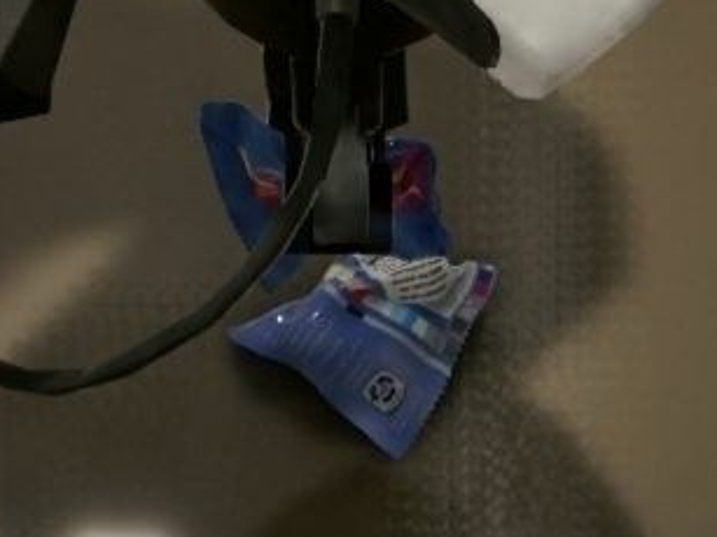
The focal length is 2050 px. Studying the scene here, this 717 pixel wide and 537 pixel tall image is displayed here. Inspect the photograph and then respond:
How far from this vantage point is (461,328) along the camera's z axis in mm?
651

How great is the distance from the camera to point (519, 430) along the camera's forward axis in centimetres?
64.7

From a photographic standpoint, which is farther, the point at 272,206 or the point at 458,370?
the point at 458,370

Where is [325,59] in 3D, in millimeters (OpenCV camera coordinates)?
(-7, -43, 421)

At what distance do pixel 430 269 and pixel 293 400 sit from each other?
60 mm

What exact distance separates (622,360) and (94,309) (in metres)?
0.170

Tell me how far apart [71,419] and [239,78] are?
5.27 inches

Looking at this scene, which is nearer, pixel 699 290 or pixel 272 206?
pixel 272 206

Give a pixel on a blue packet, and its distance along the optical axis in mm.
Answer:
[346,332], 634 mm

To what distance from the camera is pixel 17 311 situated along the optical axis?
660 millimetres

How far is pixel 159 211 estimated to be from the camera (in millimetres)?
678

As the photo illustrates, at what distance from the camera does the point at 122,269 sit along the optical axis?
0.668 m

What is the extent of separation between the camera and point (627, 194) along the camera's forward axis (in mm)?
686

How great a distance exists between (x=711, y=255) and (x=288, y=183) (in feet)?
0.754

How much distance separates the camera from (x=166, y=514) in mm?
632

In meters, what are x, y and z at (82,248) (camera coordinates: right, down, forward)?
(-0.089, -0.007, 0.671)

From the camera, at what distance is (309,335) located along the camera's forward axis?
2.076 feet
